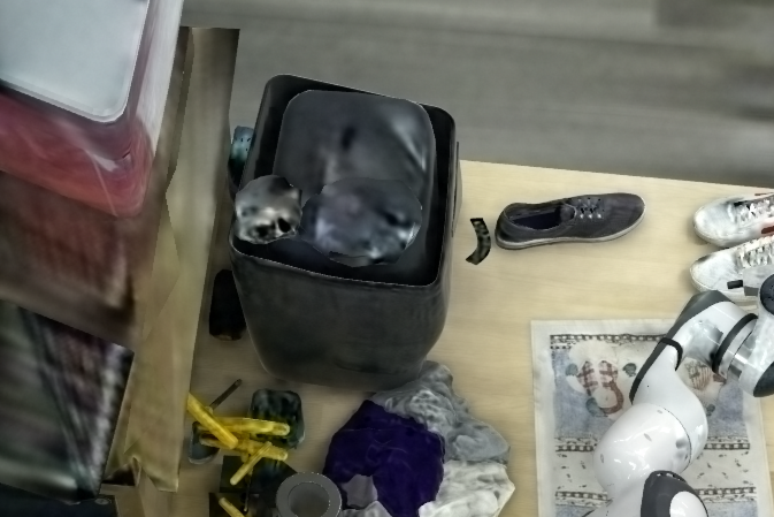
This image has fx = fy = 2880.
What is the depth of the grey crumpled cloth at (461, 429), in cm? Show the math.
Real size ≈ 18.4 cm
Opposite edges: (408, 383), (501, 463)
Size in pixels = √((501 − 408)² + (463 − 383)²) = 123 px
Depth = focal length × real size / size in pixels = 2880 × 18.4 / 123 = 430.8 cm
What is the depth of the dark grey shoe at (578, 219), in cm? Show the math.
Real size ≈ 23.5 cm
Opposite edges: (495, 226), (644, 214)
Size in pixels = √((644 − 495)² + (226 − 214)²) = 149 px
Depth = focal length × real size / size in pixels = 2880 × 23.5 / 149 = 454.2 cm
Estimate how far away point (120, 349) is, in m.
3.990
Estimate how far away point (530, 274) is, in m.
4.461
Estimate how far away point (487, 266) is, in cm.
446.6
